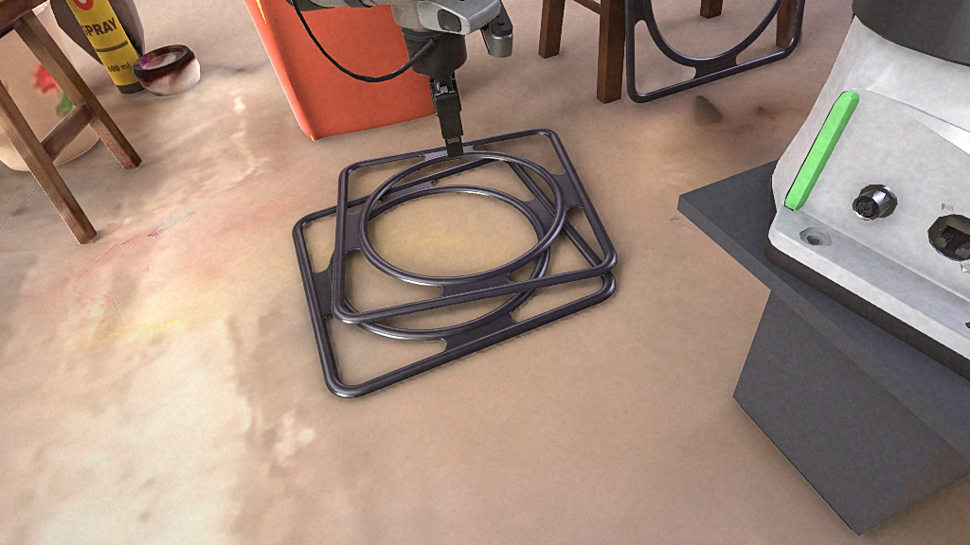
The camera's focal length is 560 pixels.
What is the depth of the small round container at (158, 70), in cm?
110.2
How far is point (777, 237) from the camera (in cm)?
31.3
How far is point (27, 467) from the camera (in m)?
0.555
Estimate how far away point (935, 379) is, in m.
0.259
